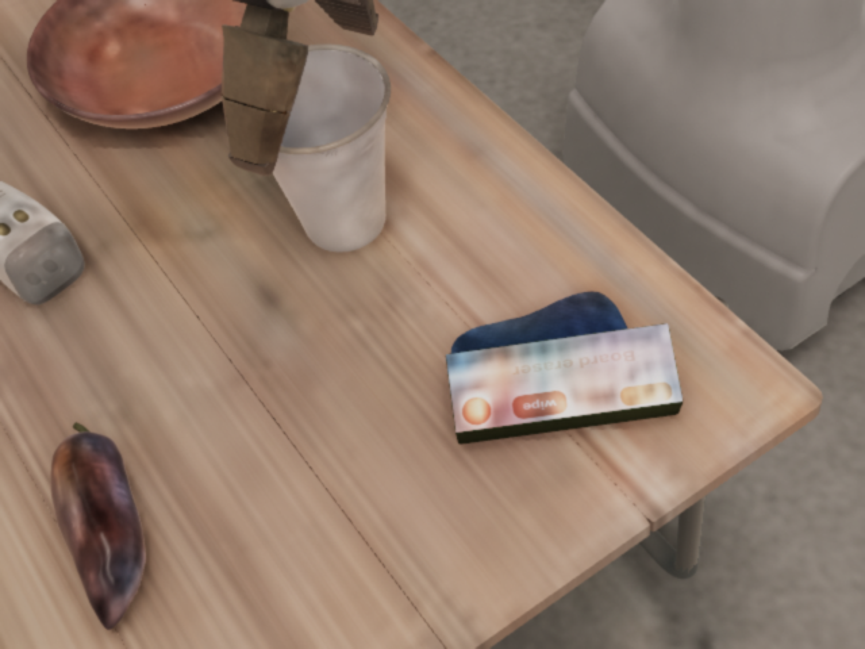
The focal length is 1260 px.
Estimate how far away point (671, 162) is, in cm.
130.4
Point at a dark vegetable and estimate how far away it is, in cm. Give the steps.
Pixel: (92, 514)
Opposite edges: (73, 434), (125, 613)
Apparent size = √((125 - 73)² + (613 - 434)²) = 186 px
Physical size ≈ 12.4 cm
Depth = focal length · physical size / apparent size = 1260 · 12.4 / 186 = 84.0 cm
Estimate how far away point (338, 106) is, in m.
0.91
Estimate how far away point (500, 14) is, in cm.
177.1
